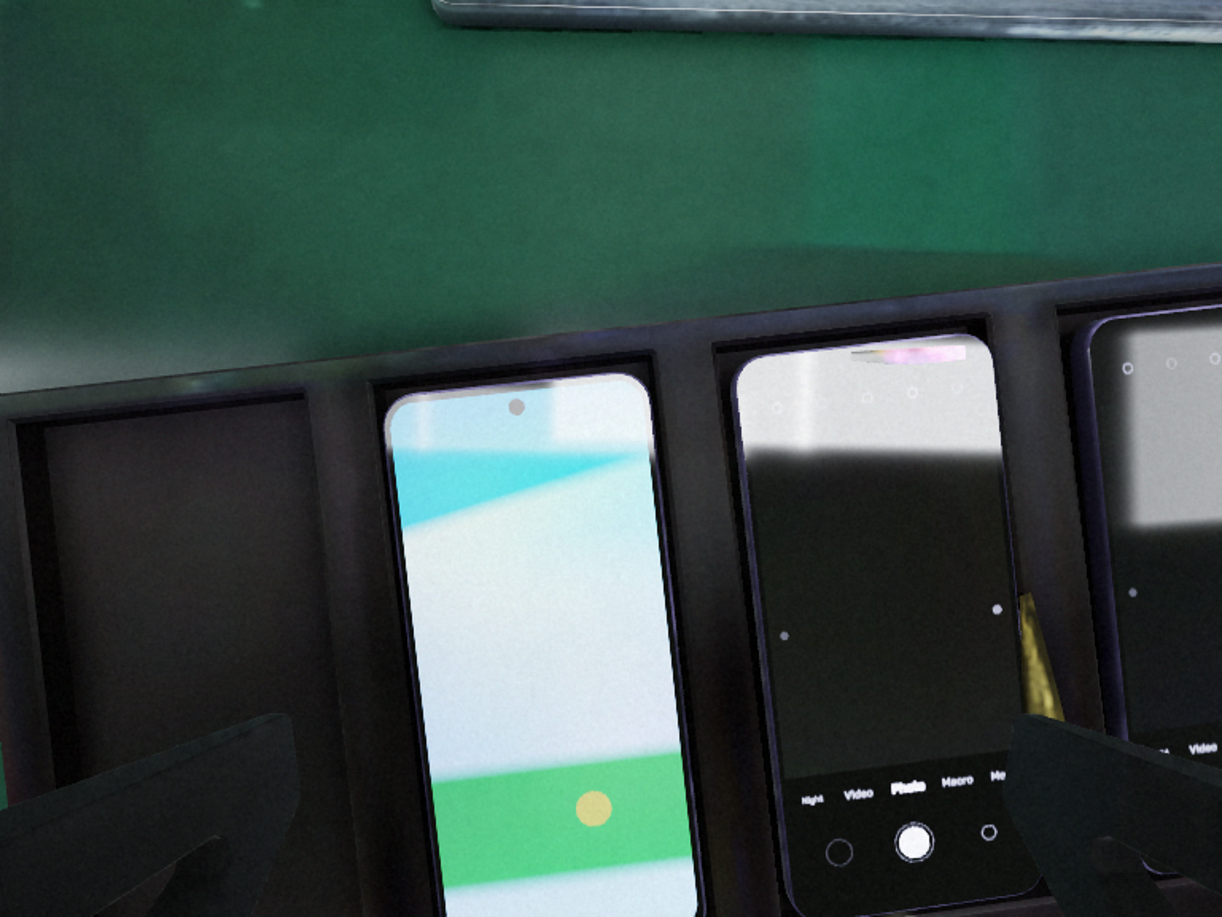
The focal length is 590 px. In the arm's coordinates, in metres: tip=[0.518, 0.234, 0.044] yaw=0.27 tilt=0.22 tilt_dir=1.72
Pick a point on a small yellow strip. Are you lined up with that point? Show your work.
Small yellow strip: at (1033, 677)
Where the gripper would land: (622, 607)
Offset right in the picture ≈ 0.119 m
Offset up in the picture ≈ -0.021 m
Picture right, in the arm's axes = (cos(yaw), sin(yaw)) = (cos(0.27), sin(0.27)) = (0.964, 0.267)
Picture up, in the arm's axes = (-sin(yaw), cos(yaw)) = (-0.267, 0.964)
Move = offset right × picture right + offset up × picture up = 0.119 × (0.964, 0.267) + (-0.021) × (-0.267, 0.964) = (0.120, 0.012) m
New position = tip + move = (0.518, 0.234) + (0.120, 0.012) = (0.638, 0.246) m
Length of the move = √(0.120² + 0.012²) = 0.121 m
Lined up (within 0.02 m)? 0.121 ≥ 0.02, so no
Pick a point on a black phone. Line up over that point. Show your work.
Black phone: at (896, 424)
Where the gripper would land: (622, 607)
Offset right in the picture ≈ 0.077 m
Offset up in the picture ≈ 0.051 m
Picture right, in the arm's axes = (cos(yaw), sin(yaw)) = (cos(0.27), sin(0.27)) = (0.964, 0.267)
Picture up, in the arm's axes = (-sin(yaw), cos(yaw)) = (-0.267, 0.964)
Move = offset right × picture right + offset up × picture up = 0.077 × (0.964, 0.267) + 0.051 × (-0.267, 0.964) = (0.061, 0.070) m
New position = tip + move = (0.518, 0.234) + (0.061, 0.070) = (0.579, 0.304) m
Length of the move = √(0.061² + 0.070²) = 0.093 m
Lined up before moving (within 0.02 m)? 0.093 ≥ 0.02, so no
